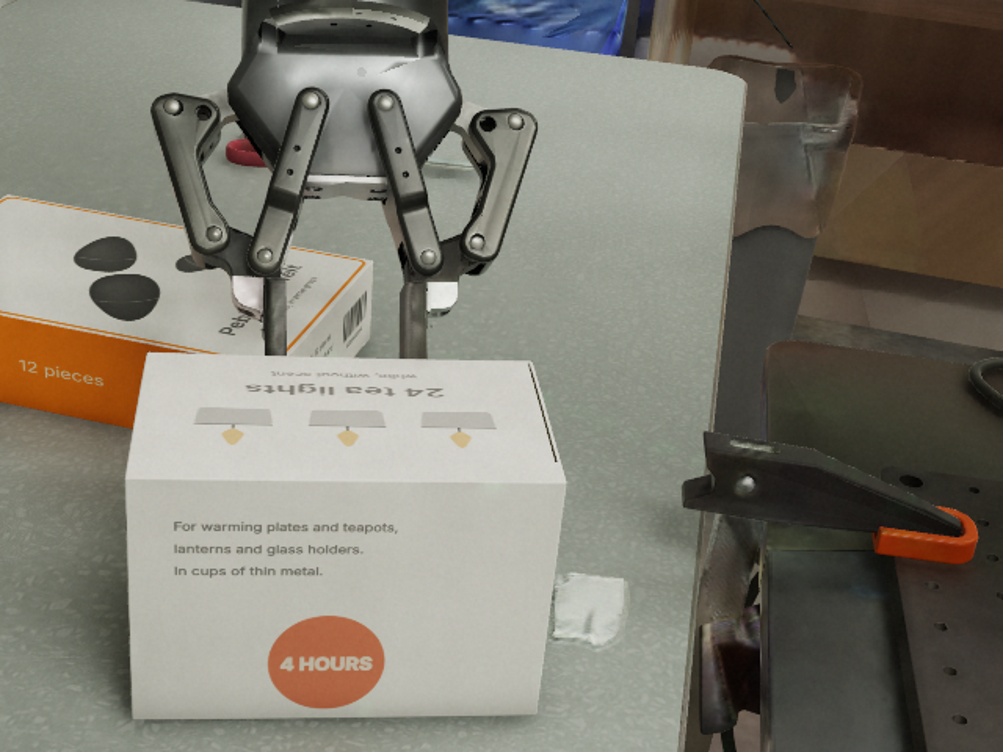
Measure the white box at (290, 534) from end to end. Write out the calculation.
Actual size ≈ 13.0 cm
Endpoints: (127, 536), (559, 532)
Apparent size = √((559 − 127)² + (536 − 532)²) = 432 px
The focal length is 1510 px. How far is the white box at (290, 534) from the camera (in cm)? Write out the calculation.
Depth = focal length × actual size / apparent size = 1510 × 13.0 / 432 = 45.4 cm
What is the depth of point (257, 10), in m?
0.529
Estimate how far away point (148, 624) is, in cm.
46.3
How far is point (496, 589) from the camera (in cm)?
47.3
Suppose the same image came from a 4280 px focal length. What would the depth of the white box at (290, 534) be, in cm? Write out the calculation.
Depth = focal length × actual size / apparent size = 4280 × 13.0 / 432 = 128.8 cm
